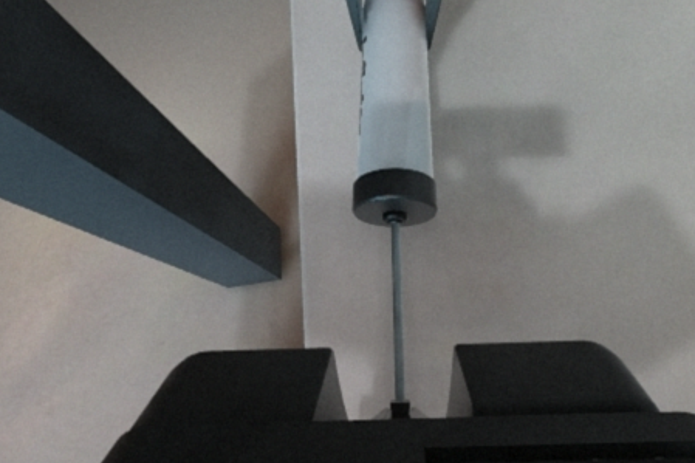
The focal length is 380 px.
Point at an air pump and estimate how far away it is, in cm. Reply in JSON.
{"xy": [398, 44], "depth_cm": 18.4}
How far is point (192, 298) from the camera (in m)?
0.98
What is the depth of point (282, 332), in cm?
93.0
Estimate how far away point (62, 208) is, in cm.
49.0
